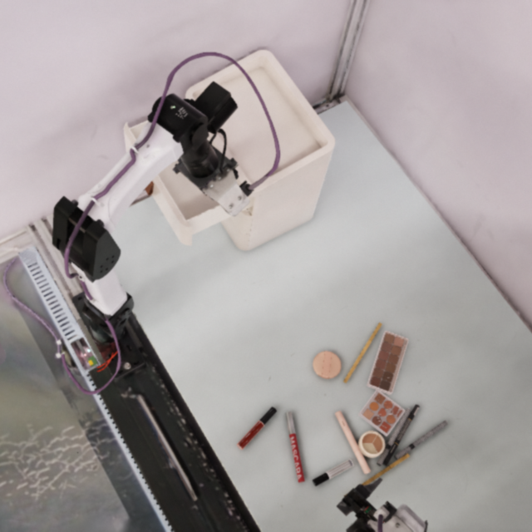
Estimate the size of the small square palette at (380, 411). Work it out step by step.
Actual span ≈ 6.9 cm
Edges: (367, 401), (396, 423)
Span in pixels = √((396 − 367)² + (423 − 401)²) = 36 px
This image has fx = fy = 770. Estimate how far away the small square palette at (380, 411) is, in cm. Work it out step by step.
Depth = focal length × actual span / span in pixels = 770 × 6.9 / 36 = 147.6 cm
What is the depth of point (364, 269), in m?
1.682
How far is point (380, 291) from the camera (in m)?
1.662
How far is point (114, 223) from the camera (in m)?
1.185
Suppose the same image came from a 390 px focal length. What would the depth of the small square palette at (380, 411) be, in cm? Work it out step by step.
Depth = focal length × actual span / span in pixels = 390 × 6.9 / 36 = 74.8 cm
